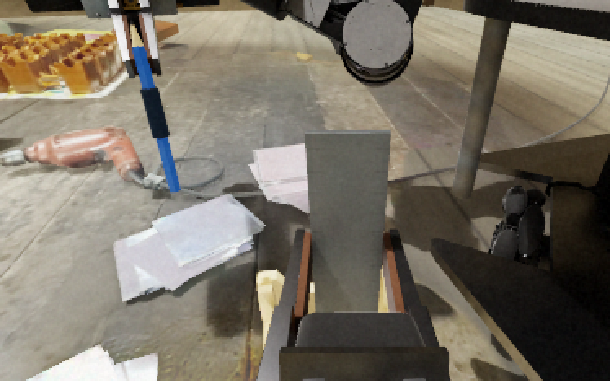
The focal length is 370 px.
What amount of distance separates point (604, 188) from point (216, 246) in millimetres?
455

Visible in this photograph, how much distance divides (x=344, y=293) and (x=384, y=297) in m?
0.077

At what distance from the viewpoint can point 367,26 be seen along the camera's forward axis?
0.379m

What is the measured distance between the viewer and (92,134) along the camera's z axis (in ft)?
2.423

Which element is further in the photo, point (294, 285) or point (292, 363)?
point (294, 285)

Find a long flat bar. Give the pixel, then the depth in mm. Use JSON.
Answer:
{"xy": [341, 236], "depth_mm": 160}

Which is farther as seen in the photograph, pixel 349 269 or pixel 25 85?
pixel 25 85

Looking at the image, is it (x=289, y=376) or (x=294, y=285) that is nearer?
(x=289, y=376)

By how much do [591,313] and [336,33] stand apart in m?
0.335

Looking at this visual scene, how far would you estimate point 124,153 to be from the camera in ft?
2.318

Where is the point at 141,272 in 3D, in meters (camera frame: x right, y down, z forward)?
(-0.199, 0.101, 0.476)

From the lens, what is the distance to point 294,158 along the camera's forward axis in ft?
2.260

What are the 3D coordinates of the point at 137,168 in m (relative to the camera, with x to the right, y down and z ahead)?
(-0.297, -0.040, 0.690)

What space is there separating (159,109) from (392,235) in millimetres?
196

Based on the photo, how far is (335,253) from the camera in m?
0.166

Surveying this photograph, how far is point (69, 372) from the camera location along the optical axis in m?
0.363

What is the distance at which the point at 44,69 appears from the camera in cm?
120.5

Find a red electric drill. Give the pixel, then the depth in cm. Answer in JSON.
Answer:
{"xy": [72, 147], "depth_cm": 72.6}

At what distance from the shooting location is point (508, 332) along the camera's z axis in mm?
226
